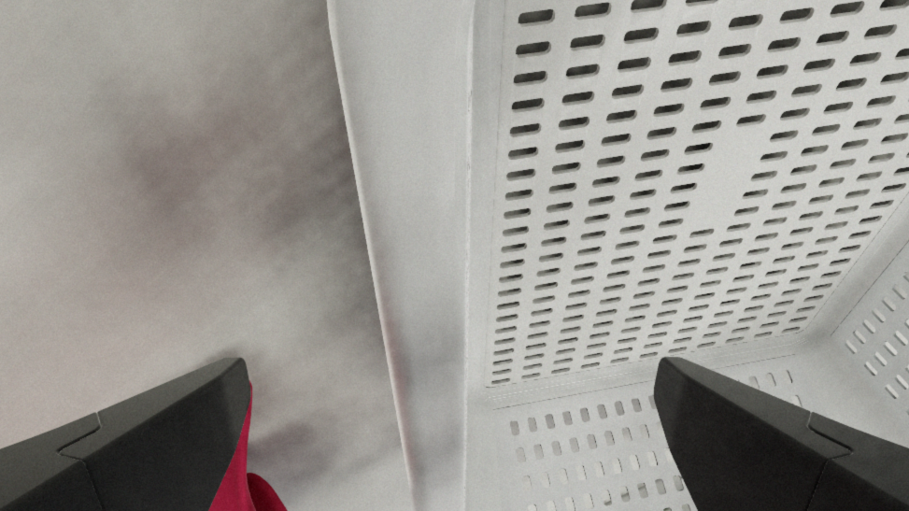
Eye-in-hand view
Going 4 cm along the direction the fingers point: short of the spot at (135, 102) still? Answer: yes
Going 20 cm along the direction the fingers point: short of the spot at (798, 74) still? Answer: no
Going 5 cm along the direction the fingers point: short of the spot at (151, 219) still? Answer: yes
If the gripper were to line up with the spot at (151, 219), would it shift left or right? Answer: Left.
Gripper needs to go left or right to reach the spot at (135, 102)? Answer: My answer: left.
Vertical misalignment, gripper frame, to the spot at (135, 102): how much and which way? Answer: Nudge it 3.6 cm up.
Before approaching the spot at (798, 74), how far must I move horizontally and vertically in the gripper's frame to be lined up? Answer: You'd move 11.2 cm to the right and 3.8 cm up.
